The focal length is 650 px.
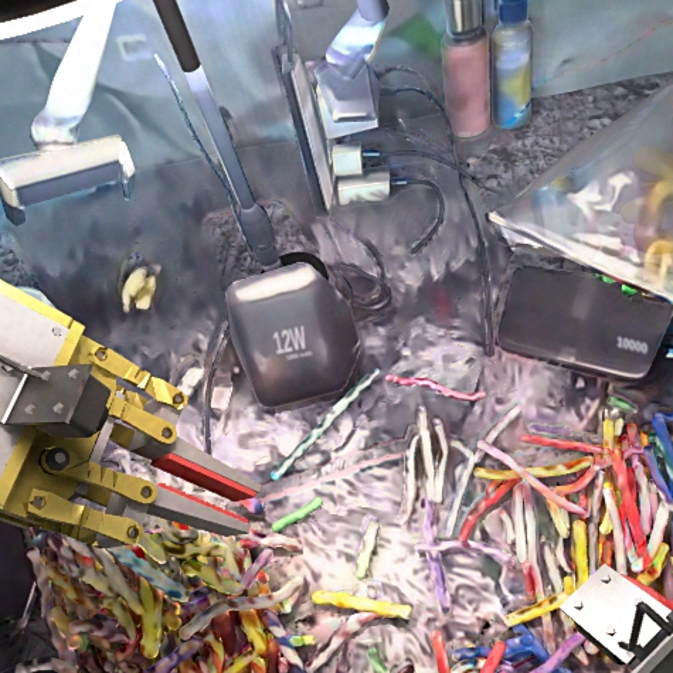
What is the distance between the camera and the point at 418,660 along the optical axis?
0.39 meters

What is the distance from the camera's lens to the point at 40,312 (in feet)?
0.97

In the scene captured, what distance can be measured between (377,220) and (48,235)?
13.81 inches

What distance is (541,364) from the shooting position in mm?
483

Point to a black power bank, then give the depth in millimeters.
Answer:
[577,337], 469 millimeters

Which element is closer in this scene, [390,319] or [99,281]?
[390,319]

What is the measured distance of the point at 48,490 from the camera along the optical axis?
281 millimetres

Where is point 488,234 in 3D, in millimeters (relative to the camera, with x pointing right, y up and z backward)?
(131, 87, -566)

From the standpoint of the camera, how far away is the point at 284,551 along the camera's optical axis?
44.1cm

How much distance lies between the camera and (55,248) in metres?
0.68

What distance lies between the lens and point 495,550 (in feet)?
1.34

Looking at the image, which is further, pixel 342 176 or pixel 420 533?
pixel 342 176

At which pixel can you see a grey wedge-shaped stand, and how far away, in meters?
[346,159], 0.591 meters

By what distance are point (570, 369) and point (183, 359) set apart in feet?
1.02

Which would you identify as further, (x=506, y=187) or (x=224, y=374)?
(x=506, y=187)

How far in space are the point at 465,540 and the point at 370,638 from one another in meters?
0.09

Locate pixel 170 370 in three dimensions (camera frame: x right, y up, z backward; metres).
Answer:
(-0.141, -0.029, -0.553)

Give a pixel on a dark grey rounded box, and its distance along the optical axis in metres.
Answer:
(308, 350), 0.487 metres

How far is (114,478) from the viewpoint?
0.30 m

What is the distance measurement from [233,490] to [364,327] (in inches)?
8.70
